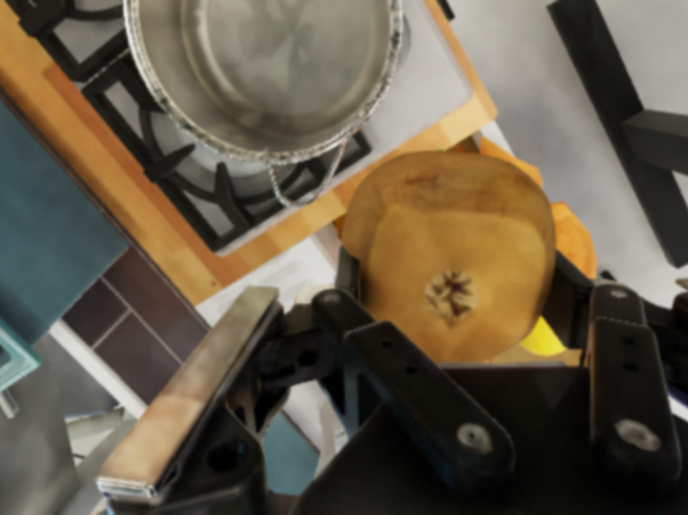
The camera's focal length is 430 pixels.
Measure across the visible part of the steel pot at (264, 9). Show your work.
Physical size: about 12.5 cm
Edges: (132, 56), (397, 56)
Apparent size = 397 - 132 = 265 px
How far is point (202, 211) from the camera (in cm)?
31.2
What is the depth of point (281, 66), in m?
0.26
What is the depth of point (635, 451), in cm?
6.4
